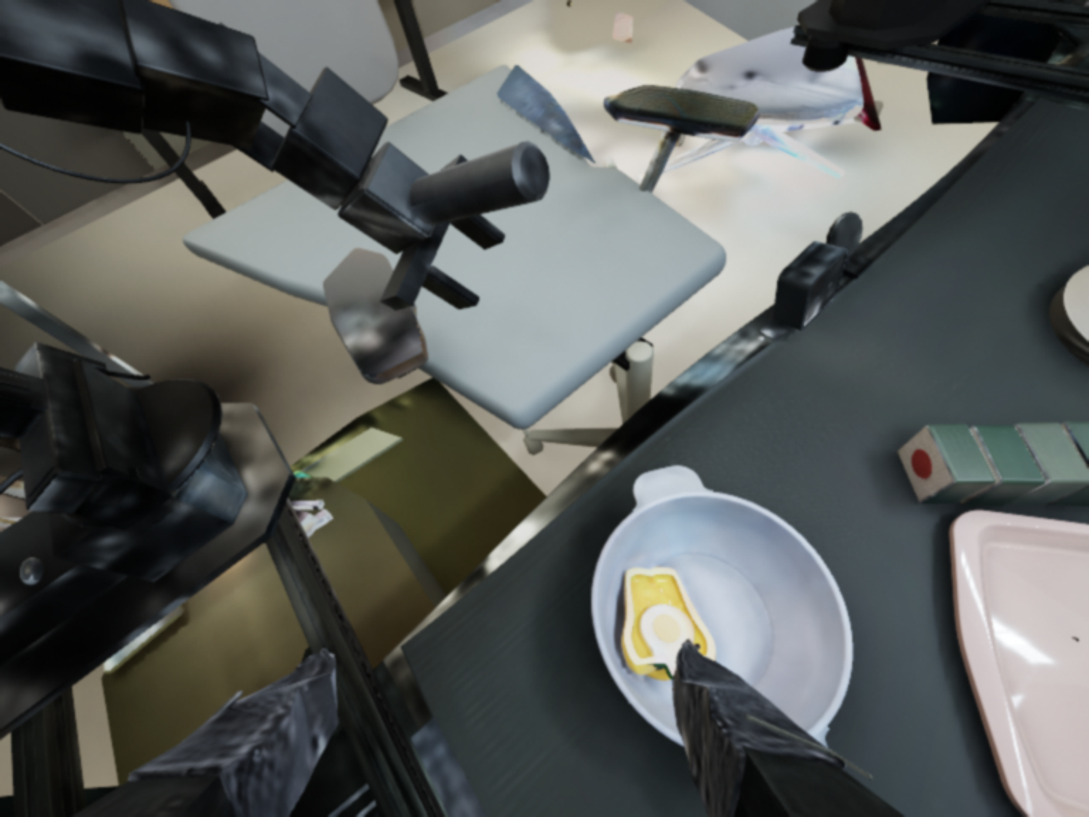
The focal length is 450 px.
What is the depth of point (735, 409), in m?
0.338
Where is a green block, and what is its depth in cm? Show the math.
Position in the image: (947, 480)
Opposite edges: (925, 426), (961, 499)
Span in the image = sqrt((961 - 925)^2 + (499 - 426)^2) = 81 px
Actual span ≈ 4.7 cm
Depth = focal length * actual span / span in the image = 450 * 4.7 / 81 = 26.1 cm
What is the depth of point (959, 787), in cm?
21.3
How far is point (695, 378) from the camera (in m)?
0.360
